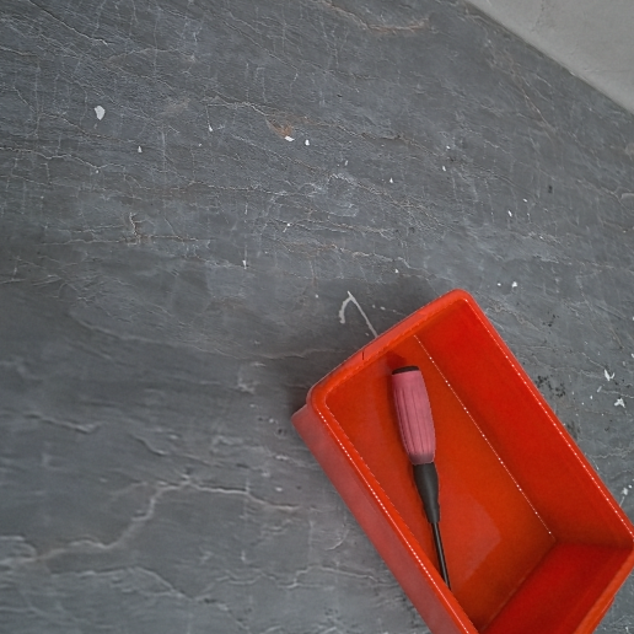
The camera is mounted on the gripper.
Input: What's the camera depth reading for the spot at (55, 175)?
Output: Maybe 32.3 cm.
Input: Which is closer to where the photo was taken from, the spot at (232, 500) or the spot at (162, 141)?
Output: The spot at (232, 500).
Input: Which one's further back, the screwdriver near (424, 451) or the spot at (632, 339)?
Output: It's the spot at (632, 339).
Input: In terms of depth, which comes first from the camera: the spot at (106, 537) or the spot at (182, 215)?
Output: the spot at (106, 537)
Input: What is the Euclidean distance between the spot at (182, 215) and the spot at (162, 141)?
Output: Somewhere around 5.6 cm.
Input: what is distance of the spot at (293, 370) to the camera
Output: Its depth is about 33.5 cm.
